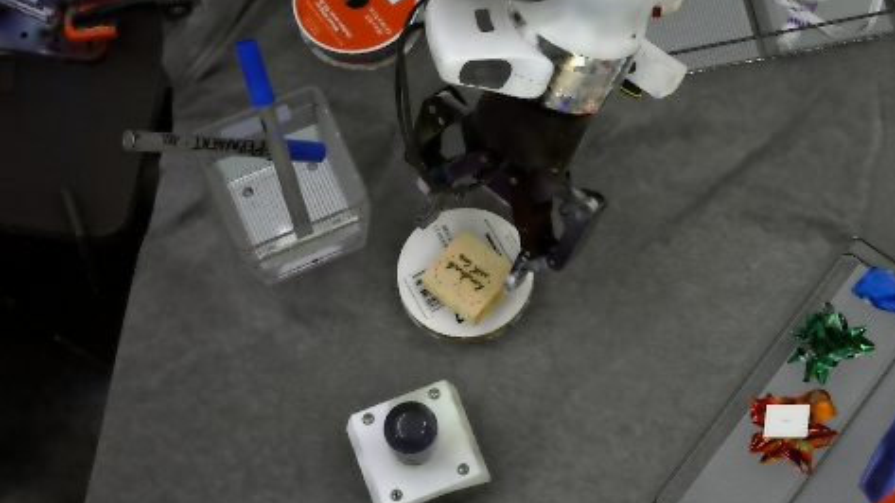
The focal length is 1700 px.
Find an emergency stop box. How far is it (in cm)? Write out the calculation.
Position in the image: (402, 477)
Endpoints: (369, 488), (478, 447)
Apparent span = √((478 − 369)² + (488 − 447)²) = 116 px
Actual span ≈ 7.9 cm
Distance = focal length × actual span ÷ apparent span = 1700 × 7.9 ÷ 116 = 115.8 cm
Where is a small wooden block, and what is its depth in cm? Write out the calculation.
Position in the image: (477, 273)
Endpoints: (441, 255), (499, 300)
Apparent span = √((499 − 441)² + (300 − 255)²) = 73 px
Actual span ≈ 5.3 cm
Distance = focal length × actual span ÷ apparent span = 1700 × 5.3 ÷ 73 = 123.4 cm
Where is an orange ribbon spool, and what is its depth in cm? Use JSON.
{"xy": [339, 40], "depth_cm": 130.5}
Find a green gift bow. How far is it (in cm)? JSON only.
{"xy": [820, 350], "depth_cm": 121.7}
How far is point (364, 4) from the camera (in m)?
1.34
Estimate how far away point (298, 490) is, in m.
1.21
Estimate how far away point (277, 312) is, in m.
1.25
